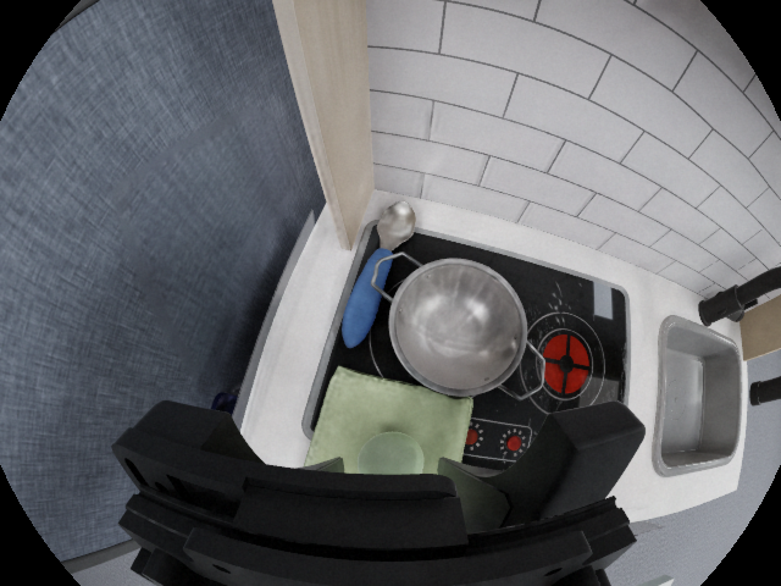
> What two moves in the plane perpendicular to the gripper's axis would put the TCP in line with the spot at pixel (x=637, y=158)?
Right by 18.2 cm; up by 18.0 cm.
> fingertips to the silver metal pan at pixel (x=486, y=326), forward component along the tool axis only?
Around 9.7 cm.
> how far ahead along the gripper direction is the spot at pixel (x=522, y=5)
Around 2.6 cm.
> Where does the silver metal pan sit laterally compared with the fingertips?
Right by 7.4 cm.
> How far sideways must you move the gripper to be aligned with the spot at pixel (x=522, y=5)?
Right by 7.0 cm.
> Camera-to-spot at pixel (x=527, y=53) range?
Around 11.7 cm.
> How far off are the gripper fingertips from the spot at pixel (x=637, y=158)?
Around 26.4 cm.
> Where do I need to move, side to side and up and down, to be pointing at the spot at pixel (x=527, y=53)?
Right by 7.9 cm; up by 22.7 cm.
